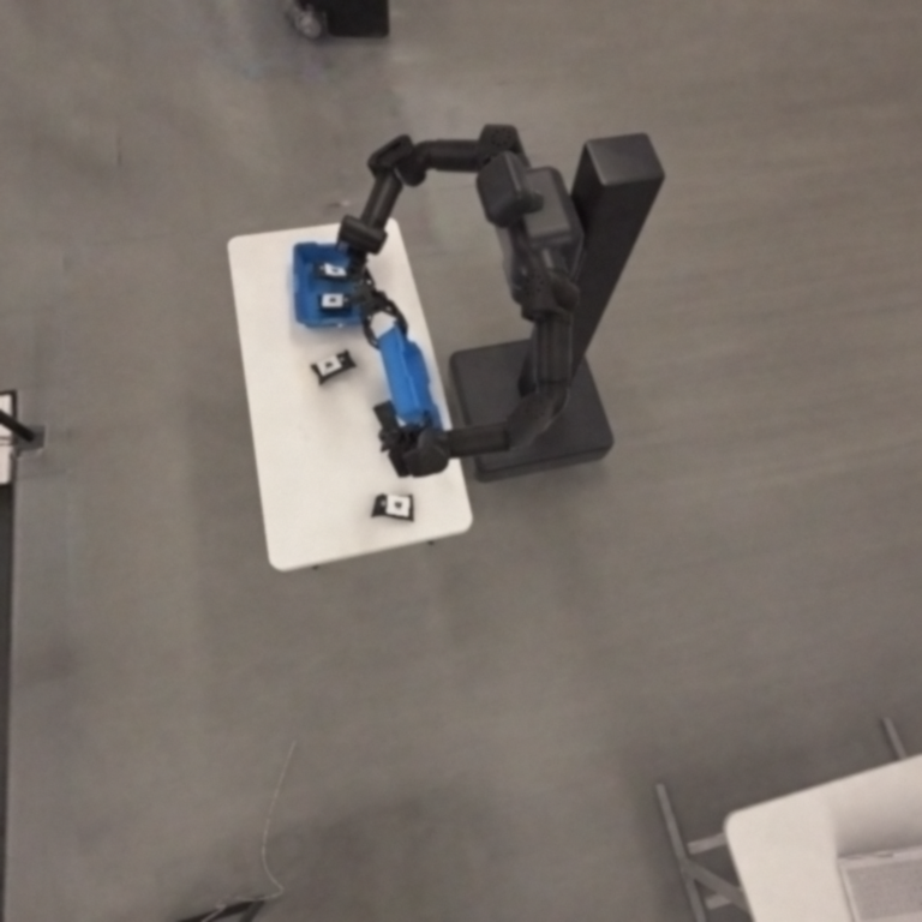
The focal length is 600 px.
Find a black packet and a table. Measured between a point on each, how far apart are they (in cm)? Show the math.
Black packet: pixel (388, 509), depth: about 174.7 cm
Table: pixel (777, 858), depth: about 154.6 cm
Difference in the image plane: about 135.1 cm
Depth difference = 174.7 - 154.6 = 20.1 cm
Total distance = sqrt(difference in the image plane^2 + depth difference^2) = sqrt(135.1^2 + 20.1^2) = 136.6 cm
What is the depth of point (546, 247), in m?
1.448
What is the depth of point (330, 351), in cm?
197.0
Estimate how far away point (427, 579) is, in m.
2.475
